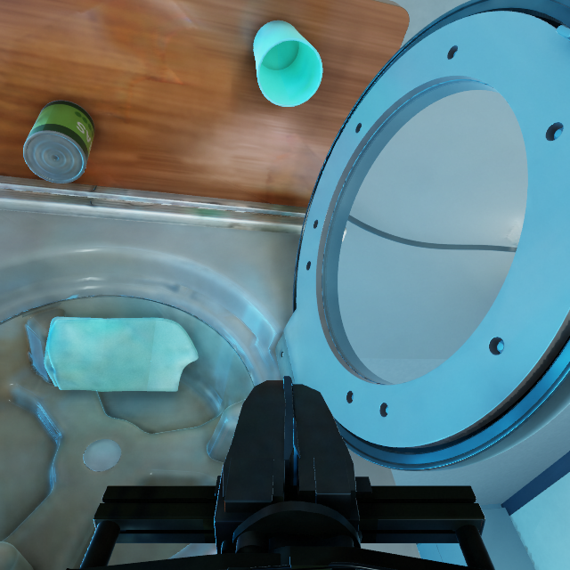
For alignment with the green can @ column 70, row 131, would you move the gripper left or right? Reply in plain English.
=> To reach the green can @ column 70, row 131, the hand has to go left.
Does the end effector need a leftward or rightward shift to align with the light turquoise folded cloth @ column 158, row 362? Reply in plain English.
=> From the hand's current position, the light turquoise folded cloth @ column 158, row 362 is to the left.
If the end effector wanted to touch the spot at column 264, row 176, how should it shift along each of its own axes? Reply in plain English.
=> In the tool frame, the spot at column 264, row 176 is offset from the fingertips by 2.4 centimetres left, 1.6 centimetres up and 34.5 centimetres forward.
Estimate the left/right move needed to align the gripper with the spot at column 199, row 372. Reply in plain English.
=> The side offset from the fingertips to the spot at column 199, row 372 works out to 8.8 centimetres left.
tcp to the green can @ column 70, row 131 along the approach axis, how far
Reply in plain English.
=> For the fingertips to be even with the green can @ column 70, row 131, the arm must advance 24.5 centimetres.
Is the turquoise cup @ column 291, row 56 less than 20 centimetres away from the gripper tips or not?
=> no
